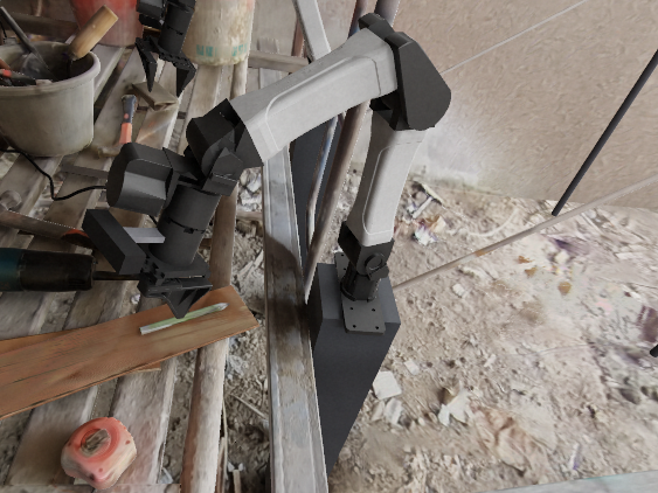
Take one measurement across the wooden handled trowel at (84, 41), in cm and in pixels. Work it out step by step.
Real span ≈ 14.4 cm
Opposite edges: (66, 64), (110, 9)
Apparent span = sqrt((110 - 66)^2 + (64 - 9)^2) = 70 px
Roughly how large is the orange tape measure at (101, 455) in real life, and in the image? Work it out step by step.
Real span ≈ 7.6 cm
Opposite edges: (76, 429), (120, 475)
Apparent span = sqrt((120 - 76)^2 + (475 - 429)^2) = 64 px
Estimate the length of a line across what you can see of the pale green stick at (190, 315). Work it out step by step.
Real span ≈ 14.2 cm
Opposite edges: (140, 331), (230, 303)
Apparent span = sqrt((230 - 140)^2 + (331 - 303)^2) = 94 px
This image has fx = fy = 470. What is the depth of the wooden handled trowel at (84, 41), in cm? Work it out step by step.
Distance from the camera = focal length * real span / apparent span = 470 * 14.4 / 70 = 96.7 cm
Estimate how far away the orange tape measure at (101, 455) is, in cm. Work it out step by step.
Distance from the camera = focal length * real span / apparent span = 470 * 7.6 / 64 = 55.8 cm
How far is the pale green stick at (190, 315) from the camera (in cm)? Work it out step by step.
Distance from the camera = focal length * real span / apparent span = 470 * 14.2 / 94 = 71.0 cm
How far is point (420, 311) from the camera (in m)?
2.228
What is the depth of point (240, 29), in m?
1.406
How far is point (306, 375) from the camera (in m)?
0.785
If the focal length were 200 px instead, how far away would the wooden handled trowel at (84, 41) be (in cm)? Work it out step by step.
Distance from the camera = focal length * real span / apparent span = 200 * 14.4 / 70 = 41.1 cm
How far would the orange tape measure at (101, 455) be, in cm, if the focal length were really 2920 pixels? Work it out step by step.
Distance from the camera = focal length * real span / apparent span = 2920 * 7.6 / 64 = 346.8 cm
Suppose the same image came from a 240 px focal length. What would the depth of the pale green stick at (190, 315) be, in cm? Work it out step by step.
Distance from the camera = focal length * real span / apparent span = 240 * 14.2 / 94 = 36.3 cm
